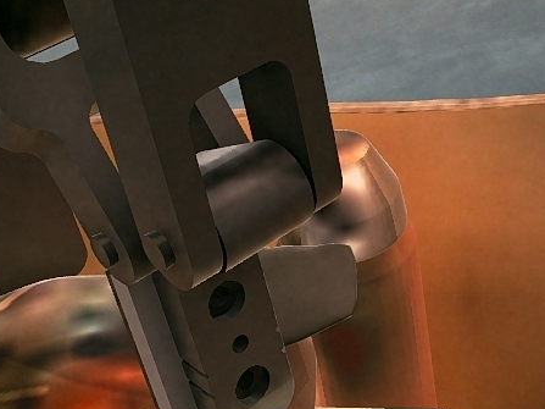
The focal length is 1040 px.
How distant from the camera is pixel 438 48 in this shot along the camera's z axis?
0.619 metres

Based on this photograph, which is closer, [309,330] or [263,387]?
[263,387]

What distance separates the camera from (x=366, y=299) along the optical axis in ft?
0.724

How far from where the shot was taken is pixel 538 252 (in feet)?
0.817

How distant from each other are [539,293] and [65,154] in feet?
0.498

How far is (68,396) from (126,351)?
0.014 metres

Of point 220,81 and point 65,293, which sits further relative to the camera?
point 65,293

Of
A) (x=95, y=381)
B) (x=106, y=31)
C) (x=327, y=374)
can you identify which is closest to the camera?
(x=106, y=31)

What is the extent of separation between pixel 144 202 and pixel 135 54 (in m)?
0.022

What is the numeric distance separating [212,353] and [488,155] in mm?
108

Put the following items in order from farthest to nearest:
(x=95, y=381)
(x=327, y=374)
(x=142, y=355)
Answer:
(x=327, y=374), (x=95, y=381), (x=142, y=355)

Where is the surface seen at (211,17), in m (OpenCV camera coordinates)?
(-0.007, -0.020, 0.113)

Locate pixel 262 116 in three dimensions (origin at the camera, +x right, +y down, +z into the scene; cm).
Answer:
(-0.1, -1.1, 13.3)

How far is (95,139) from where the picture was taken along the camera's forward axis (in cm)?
13.9

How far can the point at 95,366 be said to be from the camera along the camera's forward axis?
0.184 meters

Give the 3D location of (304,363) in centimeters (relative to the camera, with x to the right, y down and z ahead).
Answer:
(0.6, 3.1, 20.3)

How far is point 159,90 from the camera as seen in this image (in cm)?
11.2

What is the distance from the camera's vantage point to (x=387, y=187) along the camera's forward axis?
215 mm

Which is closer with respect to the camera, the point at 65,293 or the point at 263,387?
the point at 263,387

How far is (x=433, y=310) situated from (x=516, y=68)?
34.3 centimetres

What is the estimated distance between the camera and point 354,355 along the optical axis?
229 millimetres

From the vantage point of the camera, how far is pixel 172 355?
0.514 ft

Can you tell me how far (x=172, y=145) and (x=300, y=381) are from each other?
94mm
